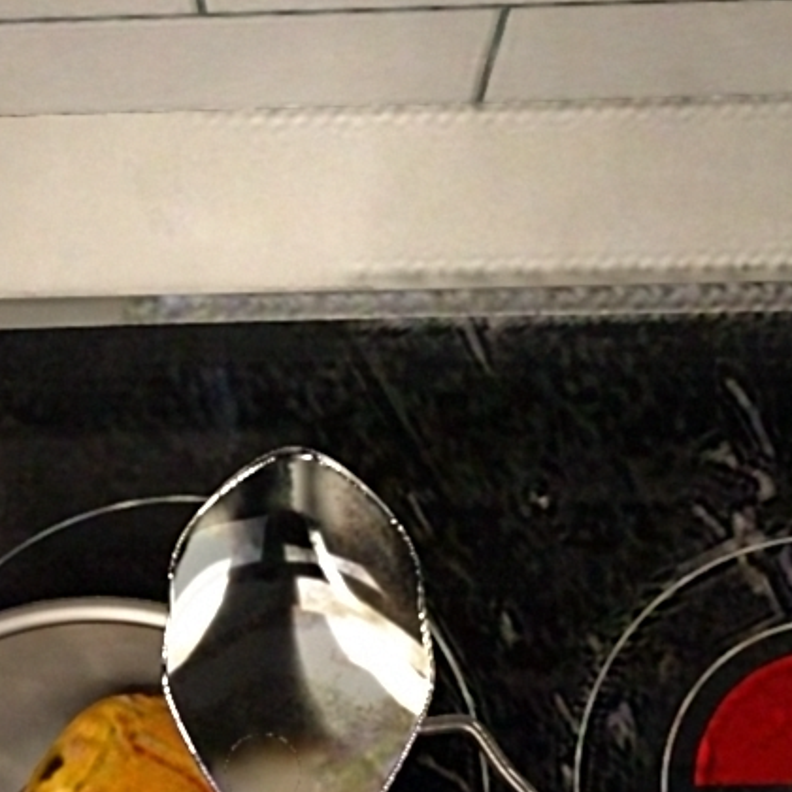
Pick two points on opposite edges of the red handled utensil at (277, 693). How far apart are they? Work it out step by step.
Physical size ≈ 3.1 cm
Edge pixels: (164, 693), (431, 693)
Apparent size = 431 − 164 = 267 px
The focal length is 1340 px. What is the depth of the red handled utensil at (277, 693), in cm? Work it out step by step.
Depth = focal length × physical size / apparent size = 1340 × 3.1 / 267 = 15.6 cm
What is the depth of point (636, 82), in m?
0.25
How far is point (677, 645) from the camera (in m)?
0.23
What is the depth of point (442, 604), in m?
0.24
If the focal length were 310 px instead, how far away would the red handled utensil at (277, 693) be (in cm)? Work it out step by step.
Depth = focal length × physical size / apparent size = 310 × 3.1 / 267 = 3.6 cm
